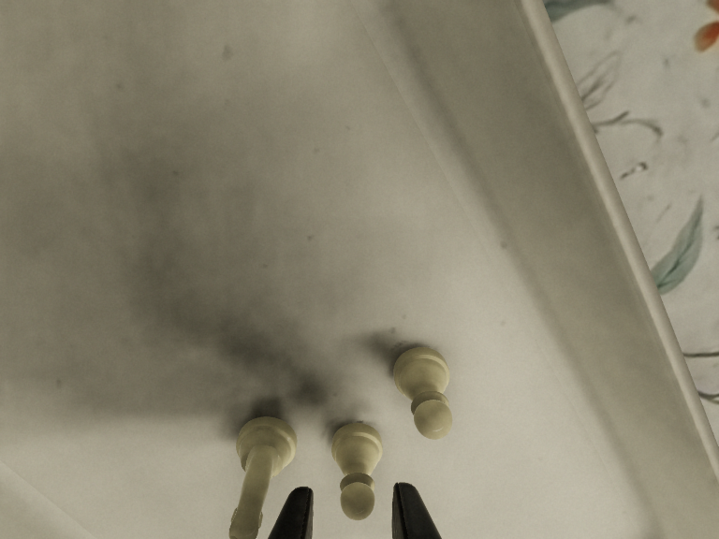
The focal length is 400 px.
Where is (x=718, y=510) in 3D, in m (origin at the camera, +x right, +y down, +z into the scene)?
(0.076, 0.051, 0.084)

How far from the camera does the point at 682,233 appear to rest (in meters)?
0.10

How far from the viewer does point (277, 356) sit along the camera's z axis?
0.11 m

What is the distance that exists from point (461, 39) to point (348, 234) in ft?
0.15

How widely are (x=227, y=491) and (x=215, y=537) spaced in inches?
0.86

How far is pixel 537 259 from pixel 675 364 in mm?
32

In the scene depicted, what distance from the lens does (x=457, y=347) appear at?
10.9 cm

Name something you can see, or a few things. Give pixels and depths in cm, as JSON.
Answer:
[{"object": "white chess pawn", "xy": [359, 453], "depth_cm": 11.0}, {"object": "white chess knight", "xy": [262, 456], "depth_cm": 10.3}]

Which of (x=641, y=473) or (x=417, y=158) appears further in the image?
(x=641, y=473)

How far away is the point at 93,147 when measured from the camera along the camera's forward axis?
89mm

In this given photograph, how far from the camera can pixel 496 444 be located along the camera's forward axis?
0.12 meters

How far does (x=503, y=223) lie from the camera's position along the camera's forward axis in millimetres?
93

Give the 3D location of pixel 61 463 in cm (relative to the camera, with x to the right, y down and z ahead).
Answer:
(-9.1, 5.9, 12.1)

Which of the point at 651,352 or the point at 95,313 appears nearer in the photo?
the point at 651,352

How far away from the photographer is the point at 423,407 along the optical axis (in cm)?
9.1

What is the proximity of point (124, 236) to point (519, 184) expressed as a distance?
91 millimetres

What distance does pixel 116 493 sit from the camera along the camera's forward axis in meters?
0.13

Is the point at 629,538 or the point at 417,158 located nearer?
the point at 417,158
